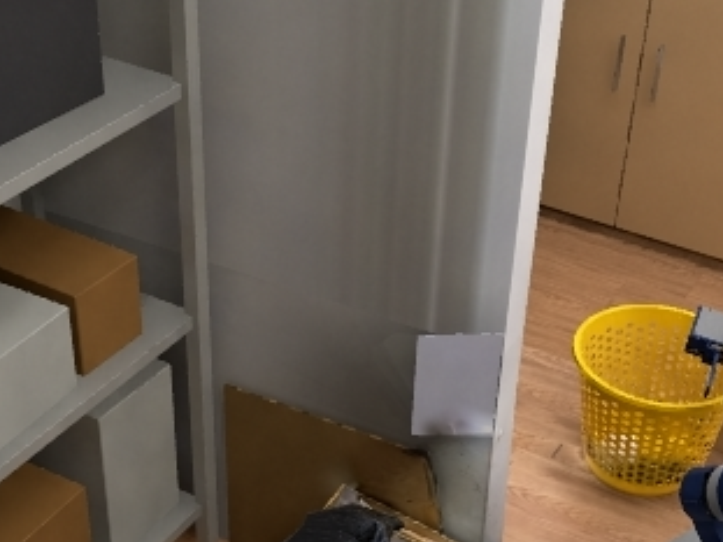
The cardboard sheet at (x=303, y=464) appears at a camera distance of 239 cm.
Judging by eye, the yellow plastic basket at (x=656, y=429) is 259 cm from the camera.
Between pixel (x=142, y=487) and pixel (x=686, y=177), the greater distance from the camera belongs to pixel (x=686, y=177).
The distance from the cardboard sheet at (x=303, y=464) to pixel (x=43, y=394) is 53 cm.
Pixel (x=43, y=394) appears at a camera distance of 204 cm.
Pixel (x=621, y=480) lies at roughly 271 cm from the camera.
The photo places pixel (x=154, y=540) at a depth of 244 cm.
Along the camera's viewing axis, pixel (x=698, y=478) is 171 cm out.
